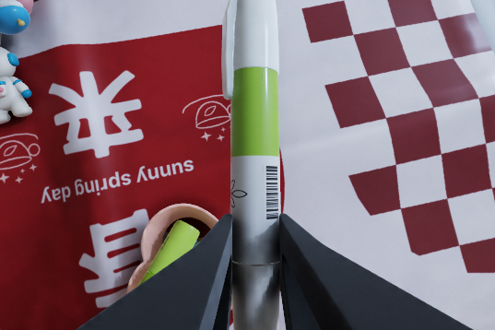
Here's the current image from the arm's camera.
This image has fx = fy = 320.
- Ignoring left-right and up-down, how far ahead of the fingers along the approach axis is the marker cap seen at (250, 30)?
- Around 24 mm to go.
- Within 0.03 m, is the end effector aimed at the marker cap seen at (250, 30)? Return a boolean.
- False
